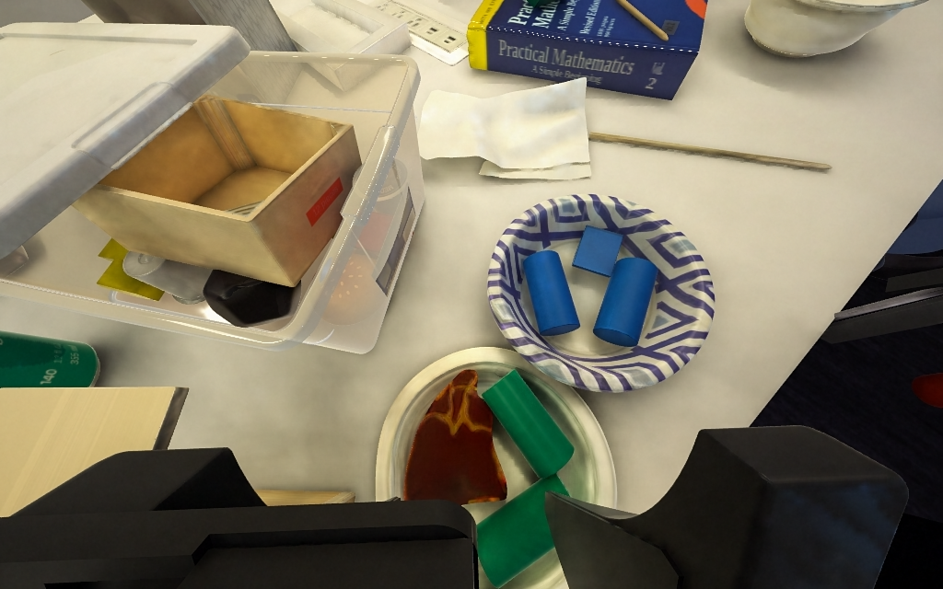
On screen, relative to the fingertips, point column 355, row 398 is higher.
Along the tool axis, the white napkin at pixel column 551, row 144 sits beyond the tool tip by 20.0 cm.
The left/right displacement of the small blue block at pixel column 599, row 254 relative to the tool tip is 10.3 cm right.
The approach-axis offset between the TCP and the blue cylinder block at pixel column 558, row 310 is 7.6 cm.
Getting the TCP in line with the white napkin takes 8.4 cm right and 21.5 cm up.
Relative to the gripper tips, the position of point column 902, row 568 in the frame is lower.
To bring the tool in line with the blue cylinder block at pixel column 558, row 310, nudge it right.
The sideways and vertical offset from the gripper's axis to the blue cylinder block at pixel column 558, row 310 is 6.1 cm right and 7.4 cm up.
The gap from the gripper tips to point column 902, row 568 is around 27.4 cm.
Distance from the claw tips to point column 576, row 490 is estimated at 7.9 cm.
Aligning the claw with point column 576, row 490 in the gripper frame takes 6.5 cm right and 3.1 cm down.
